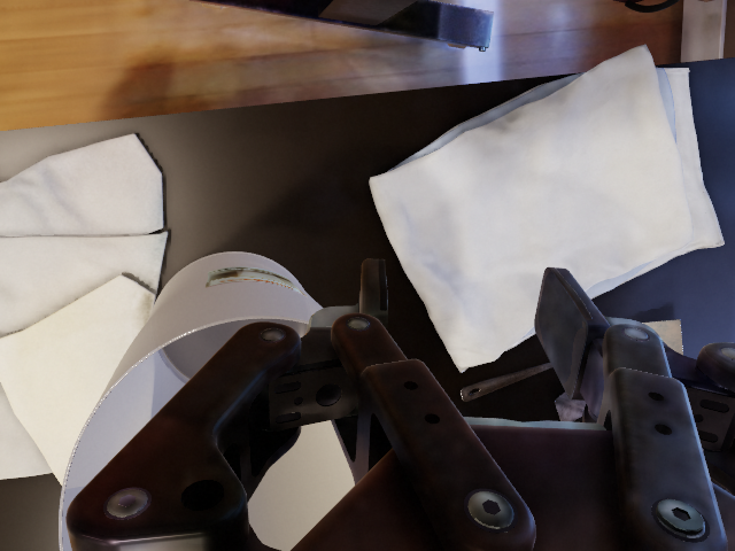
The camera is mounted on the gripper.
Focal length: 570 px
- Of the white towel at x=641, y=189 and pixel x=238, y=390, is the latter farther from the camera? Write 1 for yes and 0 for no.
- 0
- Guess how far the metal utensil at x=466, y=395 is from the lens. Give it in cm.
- Depth: 69 cm.
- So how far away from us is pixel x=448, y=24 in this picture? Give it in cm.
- 123 cm.
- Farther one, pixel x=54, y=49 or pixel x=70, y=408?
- Farther: pixel x=54, y=49
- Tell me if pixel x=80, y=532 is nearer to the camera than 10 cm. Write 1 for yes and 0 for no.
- 1
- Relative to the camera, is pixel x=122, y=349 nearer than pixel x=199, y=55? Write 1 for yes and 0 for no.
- 1
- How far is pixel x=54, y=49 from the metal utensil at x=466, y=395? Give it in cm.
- approx 106 cm
